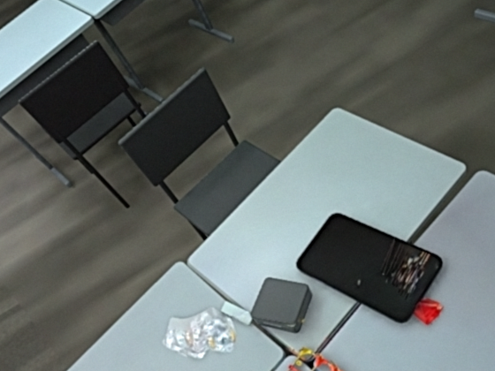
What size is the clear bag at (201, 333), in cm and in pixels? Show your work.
Physical size ≈ 20.5 cm
Opposite edges: (161, 342), (234, 327)
Size in the image = sqrt((234 - 161)^2 + (342 - 327)^2) = 75 px
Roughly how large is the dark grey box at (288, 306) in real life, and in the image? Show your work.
Physical size ≈ 13.1 cm
Opposite edges: (258, 295), (306, 313)
Size in the image = sqrt((306 - 258)^2 + (313 - 295)^2) = 51 px
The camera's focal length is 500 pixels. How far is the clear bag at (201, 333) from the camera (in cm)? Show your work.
Depth = focal length * physical size / size in the image = 500 * 20.5 / 75 = 136.7 cm
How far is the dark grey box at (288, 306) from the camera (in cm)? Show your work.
Depth = focal length * physical size / size in the image = 500 * 13.1 / 51 = 128.4 cm
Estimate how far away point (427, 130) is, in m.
2.277
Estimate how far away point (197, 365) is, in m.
1.276
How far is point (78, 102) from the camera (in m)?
2.106
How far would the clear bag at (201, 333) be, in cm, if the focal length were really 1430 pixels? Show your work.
Depth = focal length * physical size / size in the image = 1430 * 20.5 / 75 = 390.9 cm
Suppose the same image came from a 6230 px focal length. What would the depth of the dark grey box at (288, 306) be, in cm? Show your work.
Depth = focal length * physical size / size in the image = 6230 * 13.1 / 51 = 1600.3 cm
